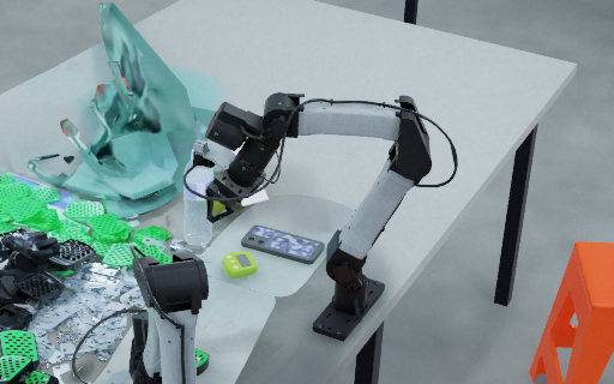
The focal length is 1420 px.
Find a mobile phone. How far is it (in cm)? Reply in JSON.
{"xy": [283, 244], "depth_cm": 291.7}
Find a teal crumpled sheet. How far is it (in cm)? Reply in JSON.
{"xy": [144, 184], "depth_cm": 306.3}
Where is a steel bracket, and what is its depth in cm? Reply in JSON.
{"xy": [113, 289], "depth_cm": 275.6}
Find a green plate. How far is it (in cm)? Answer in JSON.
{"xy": [22, 209], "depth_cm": 295.3}
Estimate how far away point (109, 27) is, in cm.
377.0
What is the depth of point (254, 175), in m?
2.58
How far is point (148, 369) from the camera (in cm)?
226.8
